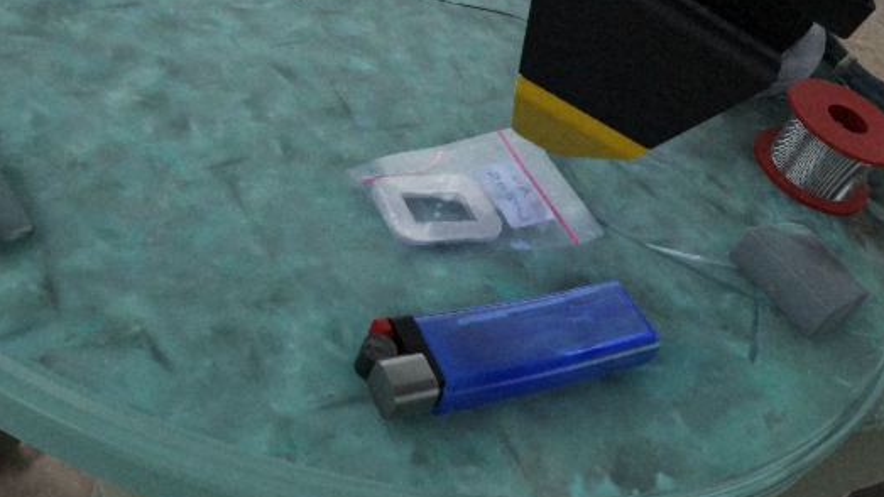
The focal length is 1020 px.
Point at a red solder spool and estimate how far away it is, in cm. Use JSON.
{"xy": [852, 151], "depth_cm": 34.7}
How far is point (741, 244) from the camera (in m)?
0.317
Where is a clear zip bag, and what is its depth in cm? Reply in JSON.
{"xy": [496, 212], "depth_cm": 29.4}
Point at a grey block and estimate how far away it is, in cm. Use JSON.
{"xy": [827, 283], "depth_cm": 30.6}
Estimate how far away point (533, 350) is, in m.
0.250
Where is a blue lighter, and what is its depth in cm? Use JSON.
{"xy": [622, 338], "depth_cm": 26.3}
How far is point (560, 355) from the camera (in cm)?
25.2
